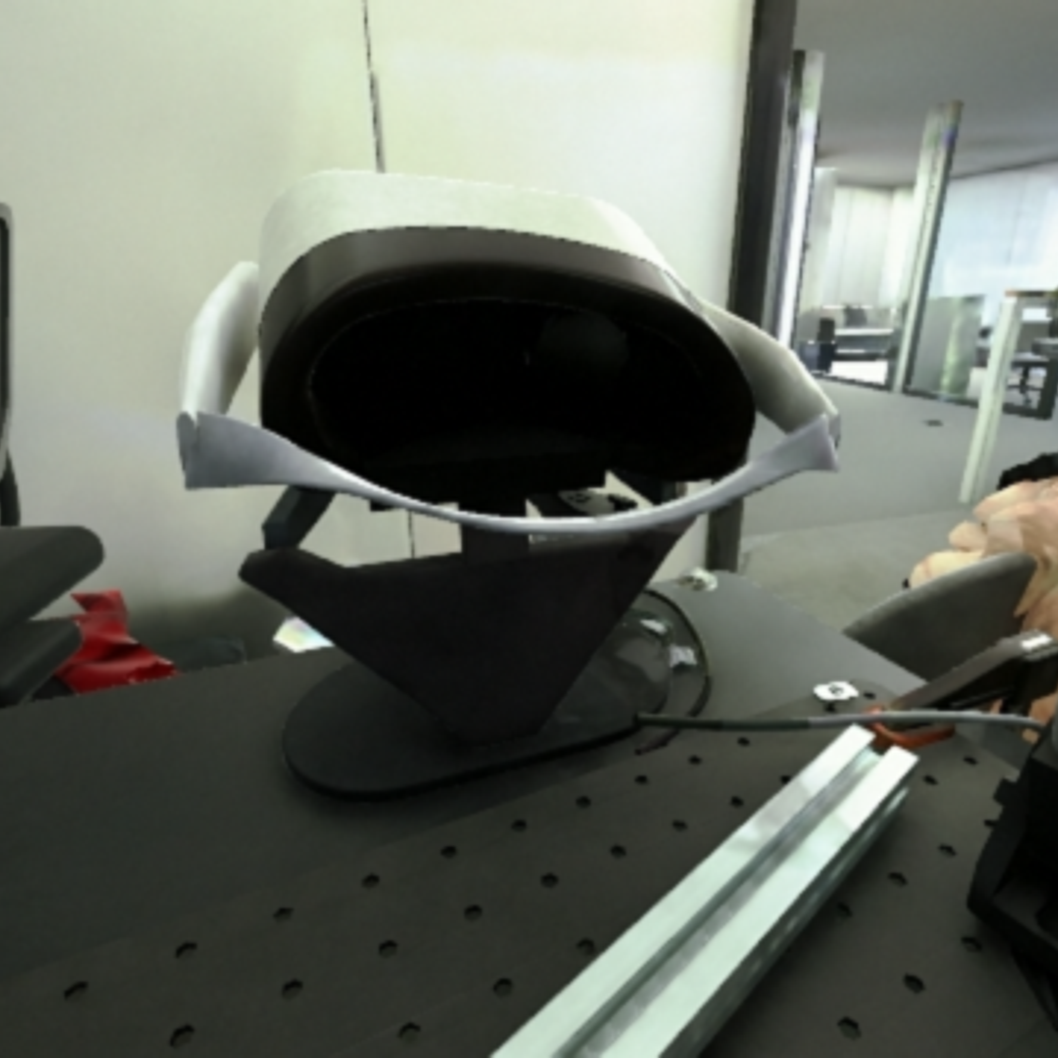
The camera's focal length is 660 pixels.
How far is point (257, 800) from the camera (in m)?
0.256
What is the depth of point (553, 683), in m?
0.282
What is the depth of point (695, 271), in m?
1.891
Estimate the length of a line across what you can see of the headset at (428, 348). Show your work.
Physical span ≈ 19.3 cm
Opposite edges: (195, 317), (828, 402)
Span in the image = √((828 - 195)² + (402 - 317)²) = 639 px
